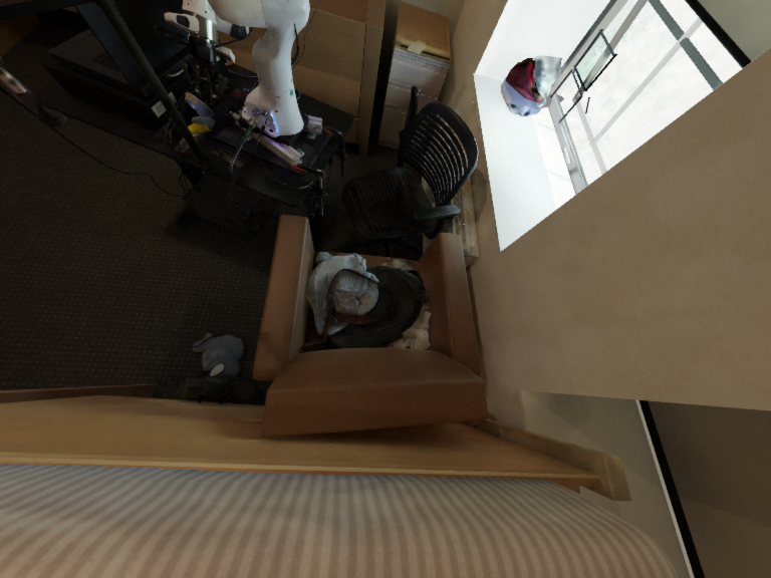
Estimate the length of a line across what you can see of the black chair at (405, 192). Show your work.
Actual span ≈ 86.1 cm
Edge pixels: (371, 243), (458, 115)
Span in pixels = √((458 - 371)² + (243 - 115)²) = 155 px
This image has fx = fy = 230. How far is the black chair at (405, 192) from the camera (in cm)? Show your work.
Depth = focal length · actual span / span in pixels = 230 · 86.1 / 155 = 127.8 cm
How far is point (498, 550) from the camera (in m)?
0.27
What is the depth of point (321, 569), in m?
0.23
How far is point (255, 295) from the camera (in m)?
1.46
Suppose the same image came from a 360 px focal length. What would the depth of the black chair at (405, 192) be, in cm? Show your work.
Depth = focal length · actual span / span in pixels = 360 · 86.1 / 155 = 200.0 cm
